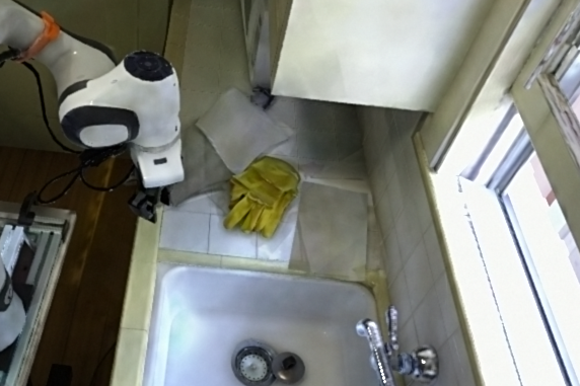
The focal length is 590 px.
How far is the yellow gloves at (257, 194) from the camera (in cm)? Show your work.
Physical size ≈ 14.7 cm
Edges: (230, 188), (290, 202)
Size in pixels = √((290 - 230)² + (202 - 188)²) = 62 px
Depth = focal length · physical size / size in pixels = 590 · 14.7 / 62 = 139.9 cm
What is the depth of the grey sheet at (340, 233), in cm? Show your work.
Physical size ≈ 16.5 cm
Edges: (296, 225), (366, 238)
Size in pixels = √((366 - 296)² + (238 - 225)²) = 71 px
Depth = focal length · physical size / size in pixels = 590 · 16.5 / 71 = 137.1 cm
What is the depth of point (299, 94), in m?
1.142
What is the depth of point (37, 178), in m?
2.568
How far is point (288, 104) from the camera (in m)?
1.666
